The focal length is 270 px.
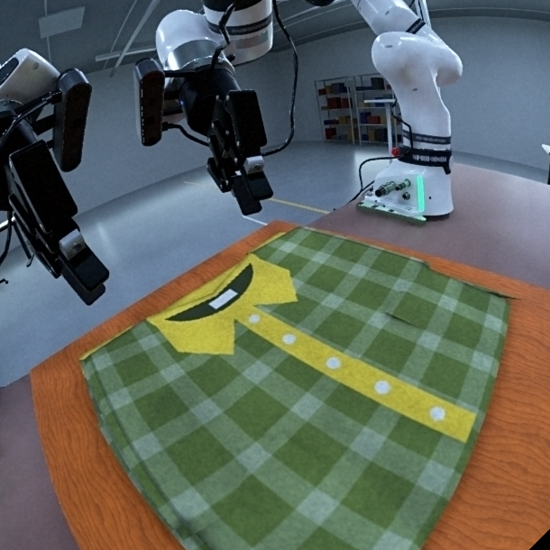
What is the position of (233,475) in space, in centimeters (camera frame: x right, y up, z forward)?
(-1.8, -9.4, 10.3)

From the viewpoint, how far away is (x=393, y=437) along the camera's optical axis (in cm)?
11.1

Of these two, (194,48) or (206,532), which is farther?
(194,48)

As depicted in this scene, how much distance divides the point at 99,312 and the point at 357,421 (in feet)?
6.798

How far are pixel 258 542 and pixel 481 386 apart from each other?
13.9cm

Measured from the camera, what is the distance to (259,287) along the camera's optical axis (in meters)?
0.233

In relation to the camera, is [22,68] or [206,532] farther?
[22,68]

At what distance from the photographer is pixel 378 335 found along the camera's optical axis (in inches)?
6.62

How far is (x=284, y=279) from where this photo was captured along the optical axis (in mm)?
235

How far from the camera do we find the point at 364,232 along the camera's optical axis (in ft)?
1.728

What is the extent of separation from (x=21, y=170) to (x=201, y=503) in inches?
7.98

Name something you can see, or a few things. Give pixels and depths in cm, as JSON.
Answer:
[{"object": "shirt", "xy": [265, 407], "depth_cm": 13.9}]

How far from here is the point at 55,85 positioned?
151 mm

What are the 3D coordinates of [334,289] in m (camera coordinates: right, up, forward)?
(0.048, -0.012, 0.213)

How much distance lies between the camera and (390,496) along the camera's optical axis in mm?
86

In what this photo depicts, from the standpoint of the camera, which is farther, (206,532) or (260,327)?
(260,327)

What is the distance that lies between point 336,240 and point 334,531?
0.766 ft

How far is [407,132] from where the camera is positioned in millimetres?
467
